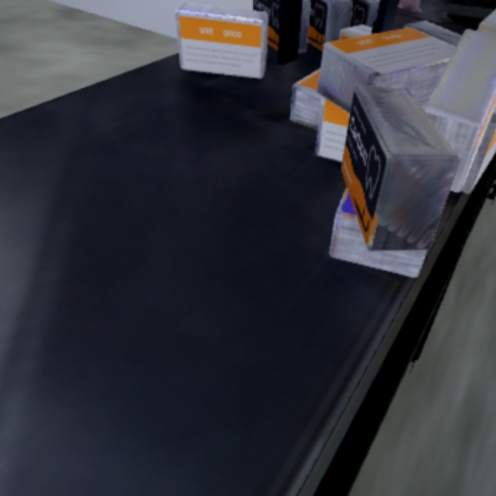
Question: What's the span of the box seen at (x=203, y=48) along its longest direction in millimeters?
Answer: 88

